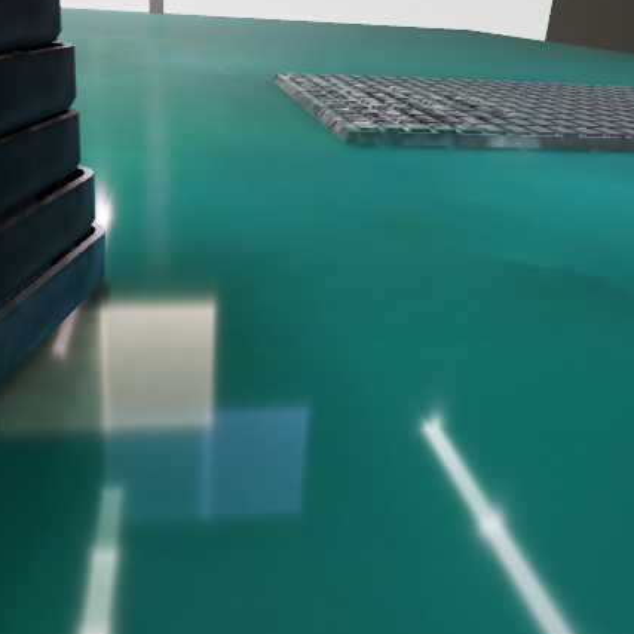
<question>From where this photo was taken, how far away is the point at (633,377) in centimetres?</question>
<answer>12.4 centimeters</answer>
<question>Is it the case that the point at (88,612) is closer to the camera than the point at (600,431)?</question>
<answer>yes</answer>
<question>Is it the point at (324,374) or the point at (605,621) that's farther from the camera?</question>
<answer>the point at (324,374)</answer>
